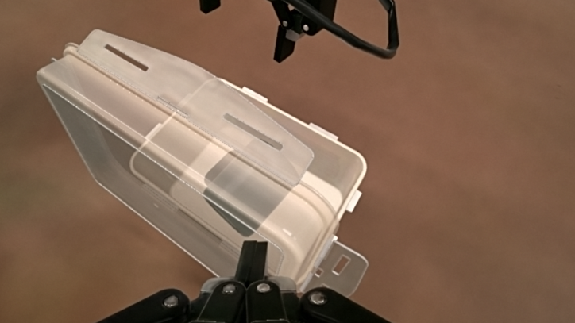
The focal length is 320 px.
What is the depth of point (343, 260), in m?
0.377
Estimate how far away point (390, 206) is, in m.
0.410
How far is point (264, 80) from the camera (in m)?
0.520
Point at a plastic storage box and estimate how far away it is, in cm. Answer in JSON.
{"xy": [279, 196], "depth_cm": 15.7}
